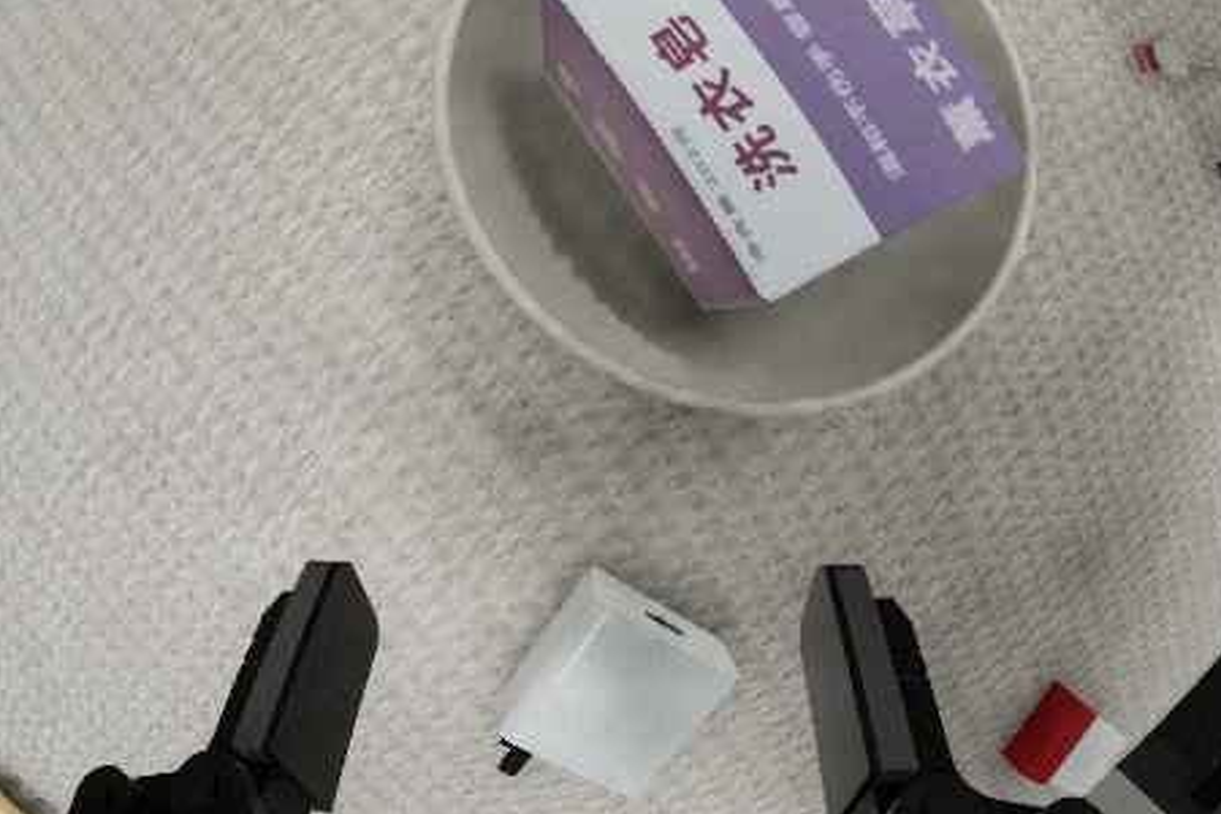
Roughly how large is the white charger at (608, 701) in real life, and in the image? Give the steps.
Physical span ≈ 5.5 cm
Endpoints: (562, 767), (672, 611)
Span in pixels = √((672 - 562)² + (767 - 611)²) = 191 px
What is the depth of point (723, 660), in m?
0.179
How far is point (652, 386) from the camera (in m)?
0.112
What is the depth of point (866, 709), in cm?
7.8
